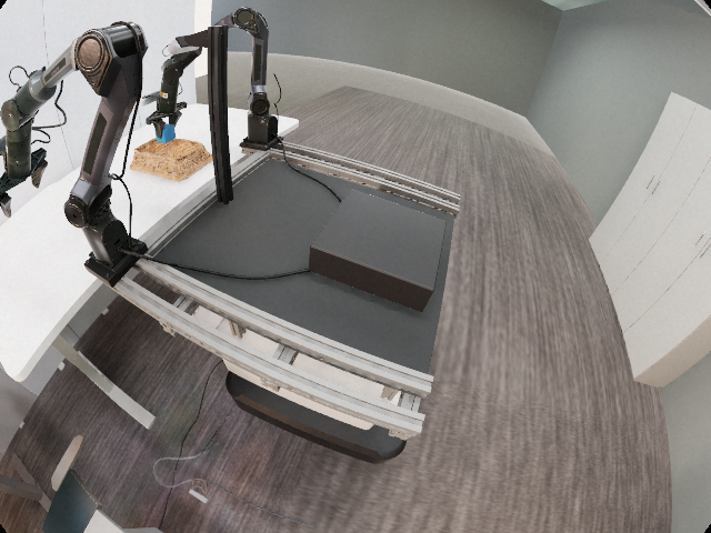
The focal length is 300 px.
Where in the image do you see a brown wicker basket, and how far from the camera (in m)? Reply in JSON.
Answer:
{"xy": [182, 147], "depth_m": 0.847}

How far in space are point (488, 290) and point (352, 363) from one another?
1.558 metres

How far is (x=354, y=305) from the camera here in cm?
55.5

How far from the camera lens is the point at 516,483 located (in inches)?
37.77

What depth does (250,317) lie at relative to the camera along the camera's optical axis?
0.473m

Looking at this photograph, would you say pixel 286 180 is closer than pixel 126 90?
No

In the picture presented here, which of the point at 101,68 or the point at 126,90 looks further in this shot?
the point at 126,90

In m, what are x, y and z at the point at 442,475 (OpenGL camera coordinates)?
(0.353, -0.848, -0.986)

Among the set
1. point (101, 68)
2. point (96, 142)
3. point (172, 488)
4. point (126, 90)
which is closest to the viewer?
point (101, 68)

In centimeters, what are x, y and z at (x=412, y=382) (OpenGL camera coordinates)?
(8.8, -17.9, -43.8)

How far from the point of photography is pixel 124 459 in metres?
0.781

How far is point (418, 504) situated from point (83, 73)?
146.4 centimetres

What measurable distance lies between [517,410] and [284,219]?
4.478 feet

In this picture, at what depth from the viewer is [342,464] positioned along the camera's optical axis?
0.985 meters

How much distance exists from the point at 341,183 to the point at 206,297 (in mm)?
514

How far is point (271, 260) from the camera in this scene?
599 millimetres

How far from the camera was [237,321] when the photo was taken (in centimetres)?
48.4

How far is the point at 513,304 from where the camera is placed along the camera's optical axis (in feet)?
5.617
